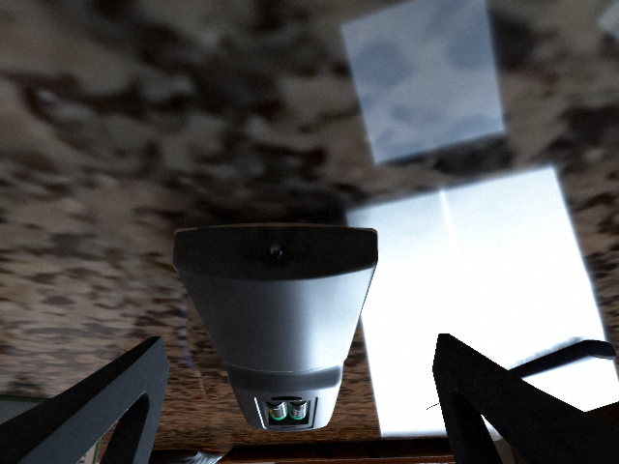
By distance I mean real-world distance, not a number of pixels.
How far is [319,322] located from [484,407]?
44 millimetres

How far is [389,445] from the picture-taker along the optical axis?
598 millimetres

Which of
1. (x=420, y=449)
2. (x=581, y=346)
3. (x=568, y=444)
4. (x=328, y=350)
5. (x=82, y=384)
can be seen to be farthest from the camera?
(x=420, y=449)

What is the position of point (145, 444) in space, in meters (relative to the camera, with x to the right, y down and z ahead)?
(-0.040, 0.052, 0.098)

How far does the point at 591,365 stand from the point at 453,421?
136mm

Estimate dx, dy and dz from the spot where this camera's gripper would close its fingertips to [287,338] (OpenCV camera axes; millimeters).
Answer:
(-4, -3, 4)

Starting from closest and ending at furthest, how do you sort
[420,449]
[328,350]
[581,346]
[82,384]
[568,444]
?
[568,444]
[82,384]
[328,350]
[581,346]
[420,449]

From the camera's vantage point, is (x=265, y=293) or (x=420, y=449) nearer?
(x=265, y=293)

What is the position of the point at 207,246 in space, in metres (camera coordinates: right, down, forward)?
(-0.023, 0.003, 0.089)

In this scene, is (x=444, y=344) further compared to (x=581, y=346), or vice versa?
(x=581, y=346)

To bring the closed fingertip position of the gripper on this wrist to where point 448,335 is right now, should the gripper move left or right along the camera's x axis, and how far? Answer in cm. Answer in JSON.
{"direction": "right", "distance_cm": 4.0}

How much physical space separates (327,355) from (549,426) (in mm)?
80

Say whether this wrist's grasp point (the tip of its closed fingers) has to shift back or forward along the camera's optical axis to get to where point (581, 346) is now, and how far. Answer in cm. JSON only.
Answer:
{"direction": "forward", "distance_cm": 6.9}

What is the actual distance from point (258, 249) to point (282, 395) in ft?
0.331

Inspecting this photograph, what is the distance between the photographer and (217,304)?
10.1cm

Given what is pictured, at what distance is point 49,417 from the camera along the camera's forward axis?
0.068 metres

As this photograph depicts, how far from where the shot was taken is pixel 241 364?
0.144m

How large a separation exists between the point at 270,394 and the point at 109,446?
0.082 metres

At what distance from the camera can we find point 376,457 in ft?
1.909

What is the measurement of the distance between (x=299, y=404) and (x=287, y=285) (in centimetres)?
11.4

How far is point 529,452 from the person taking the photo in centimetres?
6.9

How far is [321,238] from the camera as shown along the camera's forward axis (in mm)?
91

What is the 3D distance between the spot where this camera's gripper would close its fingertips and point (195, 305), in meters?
0.032

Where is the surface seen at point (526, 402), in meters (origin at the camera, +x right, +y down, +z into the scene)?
(0.039, 0.031, 0.072)

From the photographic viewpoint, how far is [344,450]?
1.971 feet

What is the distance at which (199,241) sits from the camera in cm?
9.0
